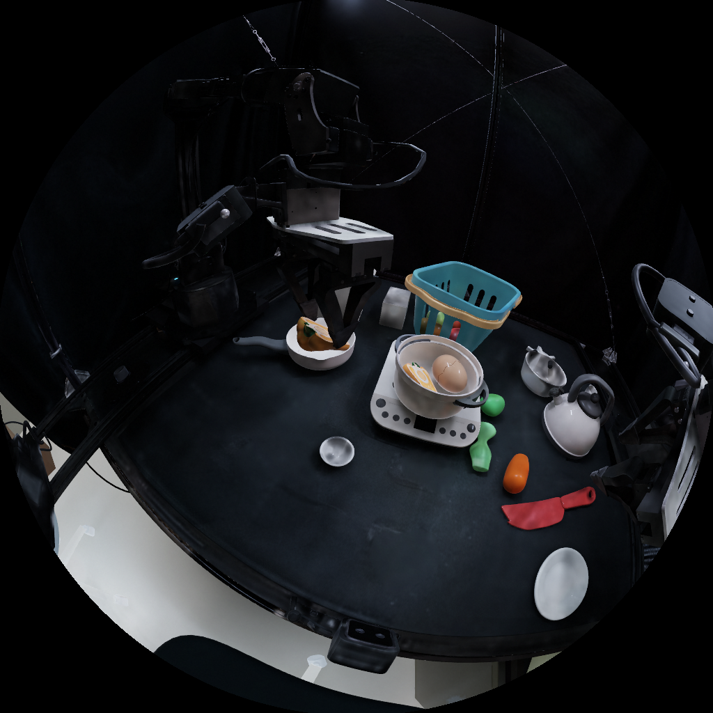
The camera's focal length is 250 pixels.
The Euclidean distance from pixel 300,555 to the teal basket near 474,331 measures 39.1 cm.
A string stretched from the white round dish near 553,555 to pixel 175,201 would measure 95.2 cm.
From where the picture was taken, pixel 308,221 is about 16.7 cm away.
